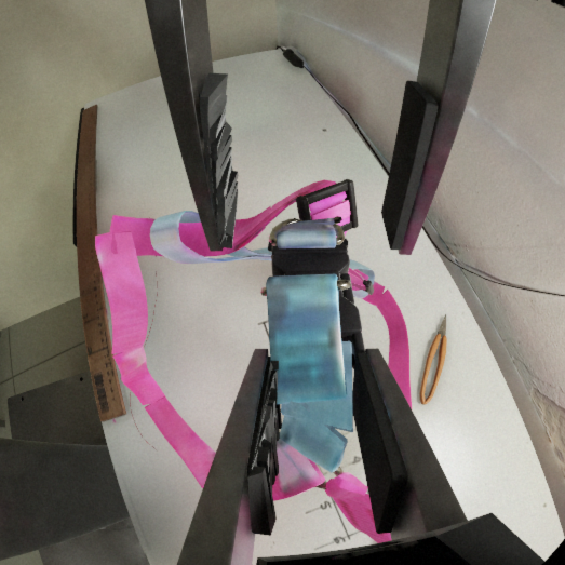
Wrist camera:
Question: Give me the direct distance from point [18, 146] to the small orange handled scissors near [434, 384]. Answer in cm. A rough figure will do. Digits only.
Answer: 95

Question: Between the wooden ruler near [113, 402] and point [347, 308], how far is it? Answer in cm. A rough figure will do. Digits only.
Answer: 33

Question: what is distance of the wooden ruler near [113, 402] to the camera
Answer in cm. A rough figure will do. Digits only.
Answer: 33

